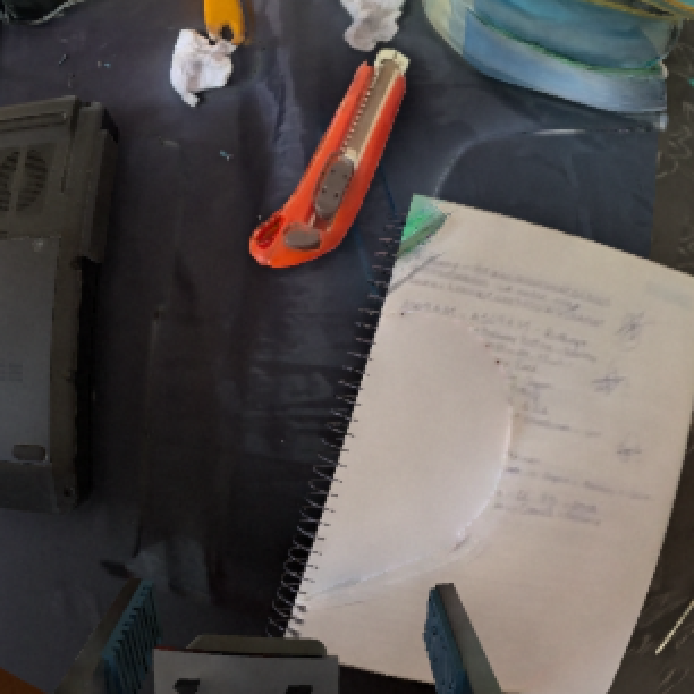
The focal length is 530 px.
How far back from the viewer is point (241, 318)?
0.30m

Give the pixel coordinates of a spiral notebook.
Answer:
(518, 441)

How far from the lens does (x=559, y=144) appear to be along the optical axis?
13.20 inches

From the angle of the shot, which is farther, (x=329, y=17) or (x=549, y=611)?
(x=329, y=17)

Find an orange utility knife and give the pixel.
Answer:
[348,175]

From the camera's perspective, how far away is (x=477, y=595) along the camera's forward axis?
0.27 metres

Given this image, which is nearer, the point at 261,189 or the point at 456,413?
the point at 456,413

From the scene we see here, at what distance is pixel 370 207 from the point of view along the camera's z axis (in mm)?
318

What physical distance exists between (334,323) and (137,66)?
22.7 centimetres

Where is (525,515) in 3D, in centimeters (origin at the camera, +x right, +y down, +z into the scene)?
(10.1, 9.4, 27.6)

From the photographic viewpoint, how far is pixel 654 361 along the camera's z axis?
0.946ft

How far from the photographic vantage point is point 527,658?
0.27 meters

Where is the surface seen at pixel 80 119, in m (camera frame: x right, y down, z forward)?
(-0.158, -0.139, 0.269)

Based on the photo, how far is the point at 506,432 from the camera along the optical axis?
28.1cm

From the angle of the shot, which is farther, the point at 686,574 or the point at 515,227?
the point at 686,574

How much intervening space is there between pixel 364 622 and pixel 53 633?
206 mm

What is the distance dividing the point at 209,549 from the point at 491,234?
24.7cm

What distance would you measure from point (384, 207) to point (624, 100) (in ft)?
0.63

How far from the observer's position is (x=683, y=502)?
12.73 inches
